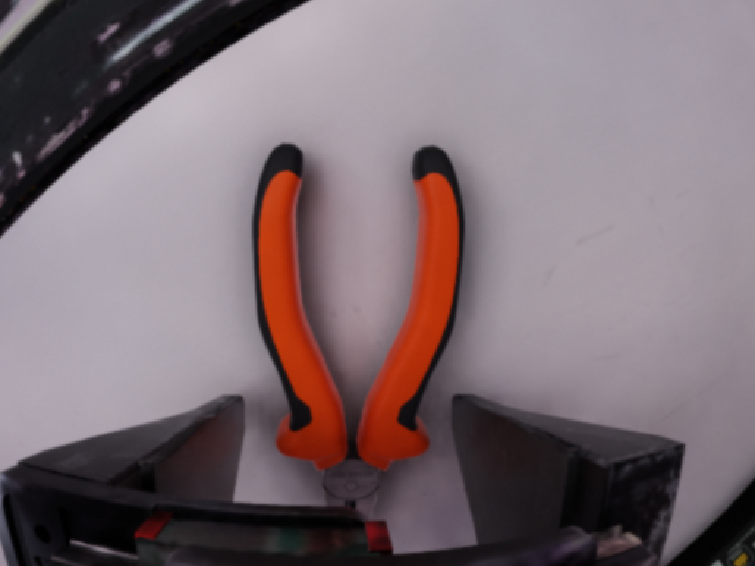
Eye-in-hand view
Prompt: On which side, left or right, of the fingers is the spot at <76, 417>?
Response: Left

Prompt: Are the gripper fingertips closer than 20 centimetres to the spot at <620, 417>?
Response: Yep

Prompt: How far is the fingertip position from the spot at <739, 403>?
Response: ~22 centimetres

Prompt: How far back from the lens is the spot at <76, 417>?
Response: ~14 centimetres

